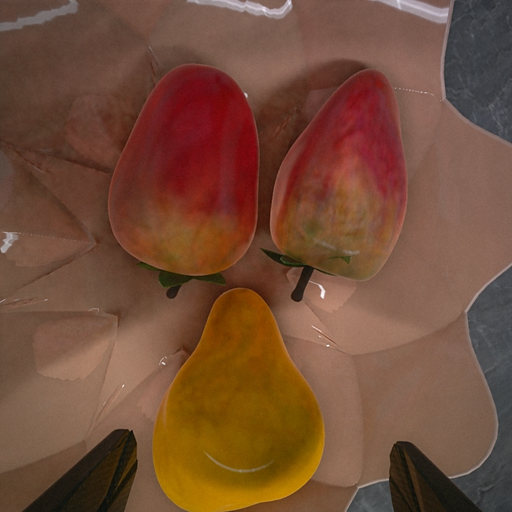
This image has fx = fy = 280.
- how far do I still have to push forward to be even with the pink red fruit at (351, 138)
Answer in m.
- 0.033 m
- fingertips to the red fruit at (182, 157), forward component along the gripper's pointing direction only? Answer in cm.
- 2.6 cm
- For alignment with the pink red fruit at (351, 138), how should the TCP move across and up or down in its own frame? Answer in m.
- right 0.026 m, up 0.093 m
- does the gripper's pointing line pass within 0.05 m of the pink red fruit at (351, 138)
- nope
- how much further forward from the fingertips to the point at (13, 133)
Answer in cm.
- 5.1 cm
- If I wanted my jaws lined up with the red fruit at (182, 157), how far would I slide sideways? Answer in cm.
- left 2.5 cm
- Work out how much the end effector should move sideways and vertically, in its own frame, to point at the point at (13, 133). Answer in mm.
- left 94 mm, up 96 mm
